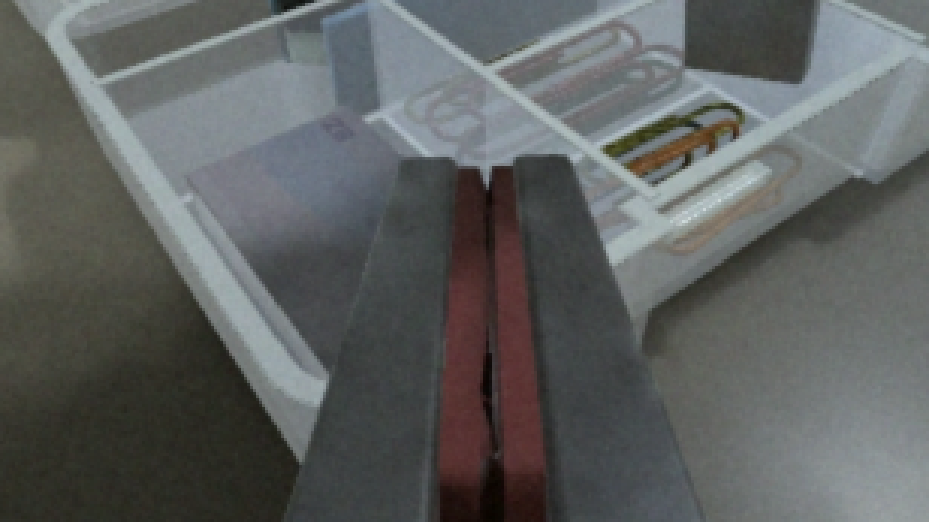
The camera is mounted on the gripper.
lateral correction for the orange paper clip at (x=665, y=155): Right by 1.1 in
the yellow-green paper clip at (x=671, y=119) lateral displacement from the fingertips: Right by 1.3 in
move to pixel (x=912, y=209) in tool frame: Right by 2.7 in, then down by 0.6 in, then forward by 1.8 in
